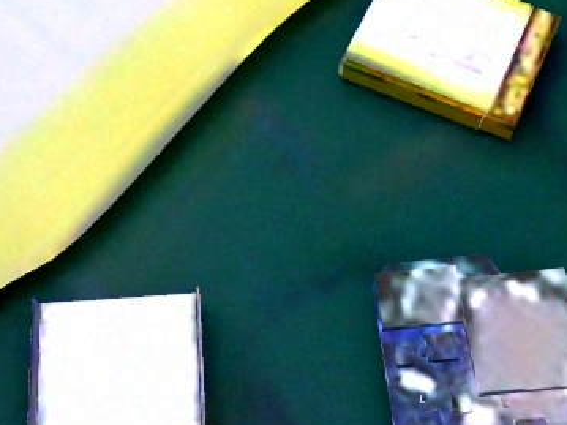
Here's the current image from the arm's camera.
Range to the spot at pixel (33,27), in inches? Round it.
7

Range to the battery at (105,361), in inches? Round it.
6

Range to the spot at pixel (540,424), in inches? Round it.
6

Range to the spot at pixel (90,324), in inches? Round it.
6

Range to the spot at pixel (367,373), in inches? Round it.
6

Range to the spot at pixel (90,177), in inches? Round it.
7

